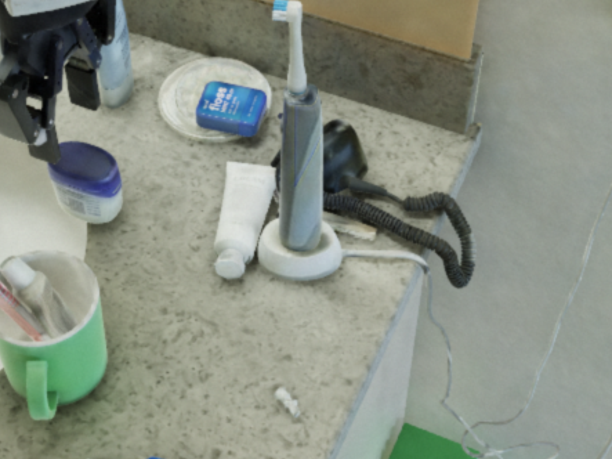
Q: Please compute the straight-line distance between the purple capped small container seen at (84, 163) and the white round charger seen at (299, 264).
(a) 26 centimetres
(b) 8 centimetres
(c) 12 centimetres
(d) 17 centimetres
A: (d) 17 centimetres
Q: What depth does the camera see the spot at pixel (532, 282) at?
(a) 244 centimetres
(b) 117 centimetres
A: (b) 117 centimetres
Q: camera to the electric toothbrush seen at (299, 202) distance pls
(a) 89 centimetres
(b) 41 centimetres
A: (a) 89 centimetres
Q: Along the viewing direction, how far away is the purple capped small container seen at (84, 163)?
(a) 94 centimetres
(b) 65 centimetres
A: (a) 94 centimetres
Q: Find the distance between the white tube seen at (245, 227) and the camera.
(a) 196 centimetres
(b) 94 centimetres
A: (b) 94 centimetres
Q: Tell me the distance from the viewpoint to the spot at pixel (264, 275).
(a) 65 centimetres
(b) 95 centimetres
A: (b) 95 centimetres
Q: How far from the camera would you say the blue floss container seen at (242, 118) is?
(a) 156 centimetres
(b) 102 centimetres
A: (b) 102 centimetres
